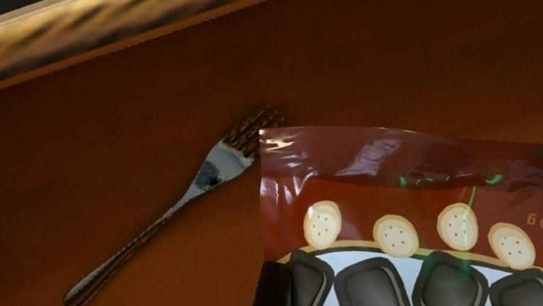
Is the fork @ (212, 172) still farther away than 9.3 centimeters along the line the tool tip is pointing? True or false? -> True.
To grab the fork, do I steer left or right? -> left
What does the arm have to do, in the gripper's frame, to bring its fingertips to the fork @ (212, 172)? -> Left: 9.4 centimeters, down: 2.4 centimeters, forward: 19.6 centimeters.
